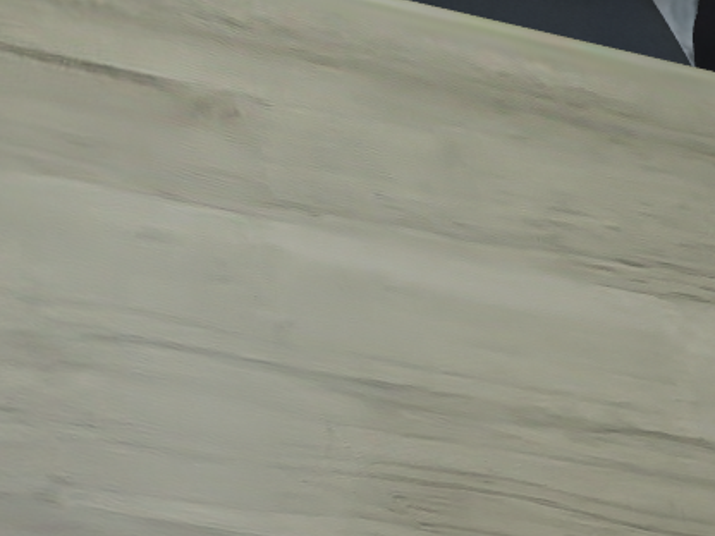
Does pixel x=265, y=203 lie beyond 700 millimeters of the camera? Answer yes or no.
no

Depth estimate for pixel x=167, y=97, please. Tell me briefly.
I'd say 364 millimeters.

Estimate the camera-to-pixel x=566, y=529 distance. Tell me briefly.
Approximately 297 millimeters.

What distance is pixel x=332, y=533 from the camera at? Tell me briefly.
It's roughly 280 millimeters from the lens.

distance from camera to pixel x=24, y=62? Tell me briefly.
Estimated at 358 millimeters.

